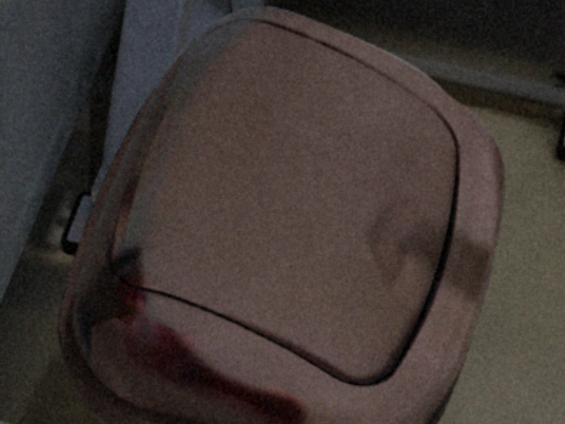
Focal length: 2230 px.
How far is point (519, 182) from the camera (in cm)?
307.1
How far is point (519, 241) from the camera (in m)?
3.016
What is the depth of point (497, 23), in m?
2.968
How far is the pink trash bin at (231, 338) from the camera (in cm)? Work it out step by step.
Physical size ≈ 40.0 cm
Opposite edges: (73, 261), (457, 381)
Size in pixels = sqrt((457 - 73)^2 + (381 - 261)^2) = 402 px
Depth = focal length * physical size / size in pixels = 2230 * 40.0 / 402 = 221.9 cm
